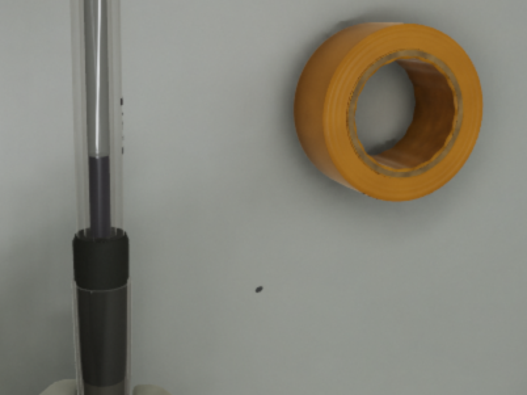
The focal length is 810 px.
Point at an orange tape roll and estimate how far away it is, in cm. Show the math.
Position in the image: (321, 78)
Endpoints: (293, 112), (482, 112)
Span in the image = 482 − 293 = 189 px
Actual span ≈ 4.4 cm
Distance = focal length × actual span ÷ span in the image = 810 × 4.4 ÷ 189 = 18.9 cm
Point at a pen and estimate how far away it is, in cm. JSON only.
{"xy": [92, 147], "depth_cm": 13.9}
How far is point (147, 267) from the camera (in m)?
0.195
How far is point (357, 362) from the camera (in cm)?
21.5
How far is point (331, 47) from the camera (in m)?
0.191
